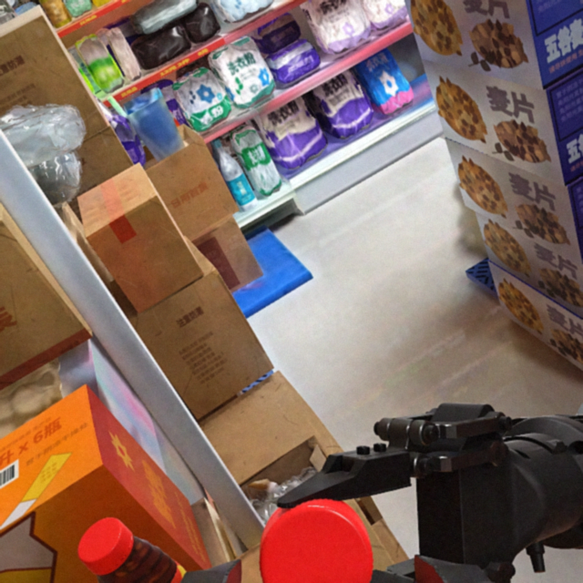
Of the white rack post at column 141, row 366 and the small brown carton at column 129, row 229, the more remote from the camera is the small brown carton.
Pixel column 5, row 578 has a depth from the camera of 0.97 m.
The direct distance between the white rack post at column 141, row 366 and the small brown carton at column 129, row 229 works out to 0.70 m.
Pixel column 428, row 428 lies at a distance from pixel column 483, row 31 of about 1.17 m.
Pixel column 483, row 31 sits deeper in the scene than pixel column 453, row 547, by 0.97 m.
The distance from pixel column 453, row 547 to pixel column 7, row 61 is 1.75 m.
